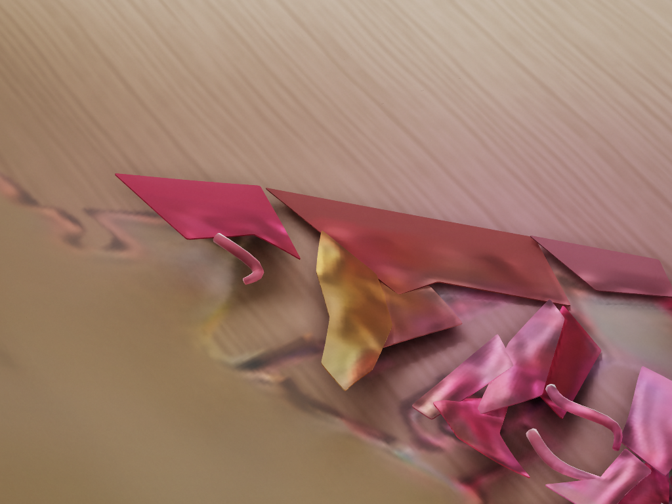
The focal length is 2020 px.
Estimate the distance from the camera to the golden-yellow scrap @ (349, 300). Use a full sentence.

Along the camera's viewing axis, the golden-yellow scrap @ (349, 300) is 785 mm out.

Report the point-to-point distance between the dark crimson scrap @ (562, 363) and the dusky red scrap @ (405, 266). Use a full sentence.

The estimated distance from the dusky red scrap @ (405, 266) to the dark crimson scrap @ (562, 363) is 78 mm.

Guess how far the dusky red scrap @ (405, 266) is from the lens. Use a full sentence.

The camera is separated from the dusky red scrap @ (405, 266) by 807 mm.

